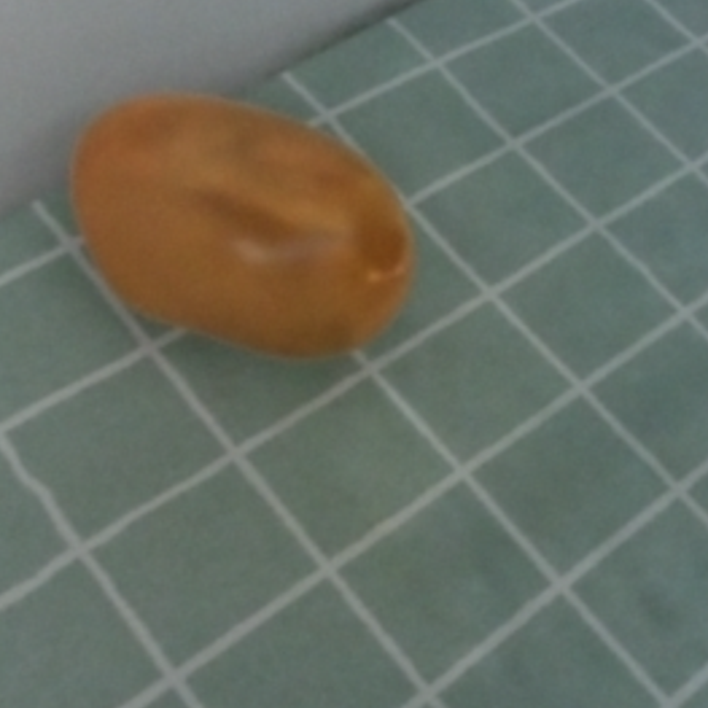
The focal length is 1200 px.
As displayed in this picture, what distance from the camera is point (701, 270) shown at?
1.244ft

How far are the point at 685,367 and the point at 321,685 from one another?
0.147 meters

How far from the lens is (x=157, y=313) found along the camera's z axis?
307 mm

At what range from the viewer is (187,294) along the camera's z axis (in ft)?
0.972

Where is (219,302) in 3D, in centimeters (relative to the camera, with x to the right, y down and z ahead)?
(-3.3, -1.3, 29.4)

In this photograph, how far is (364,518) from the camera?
31.3 centimetres

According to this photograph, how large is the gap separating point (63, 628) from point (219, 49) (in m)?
0.189

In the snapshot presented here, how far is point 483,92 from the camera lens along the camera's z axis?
0.402 metres

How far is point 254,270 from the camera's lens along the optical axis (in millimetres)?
286

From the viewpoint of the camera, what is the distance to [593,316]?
1.187ft

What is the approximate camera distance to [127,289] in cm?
30.3

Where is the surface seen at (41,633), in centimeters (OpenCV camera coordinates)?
(-7.3, 6.6, 28.2)
